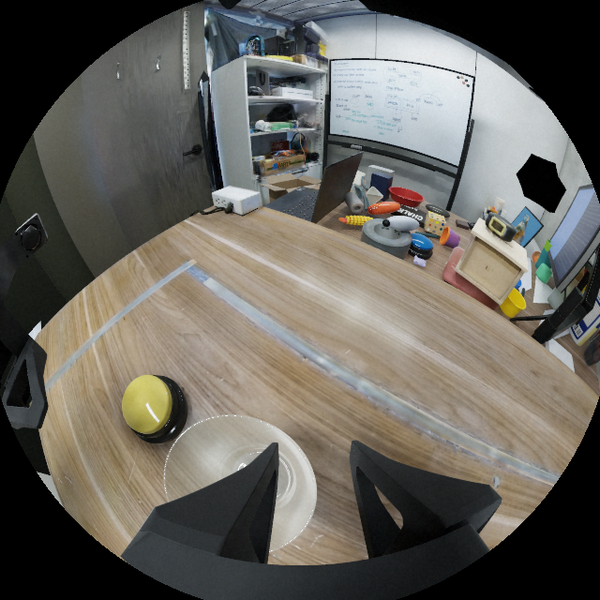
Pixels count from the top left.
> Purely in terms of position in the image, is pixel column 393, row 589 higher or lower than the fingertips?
Lower
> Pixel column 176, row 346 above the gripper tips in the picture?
Yes
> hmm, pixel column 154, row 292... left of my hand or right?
Left
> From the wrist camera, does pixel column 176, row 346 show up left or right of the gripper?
Left
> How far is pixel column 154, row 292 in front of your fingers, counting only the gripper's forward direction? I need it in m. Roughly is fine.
0.25 m
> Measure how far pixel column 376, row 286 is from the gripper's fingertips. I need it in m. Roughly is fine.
0.29 m
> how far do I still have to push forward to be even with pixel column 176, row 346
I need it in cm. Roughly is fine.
17 cm
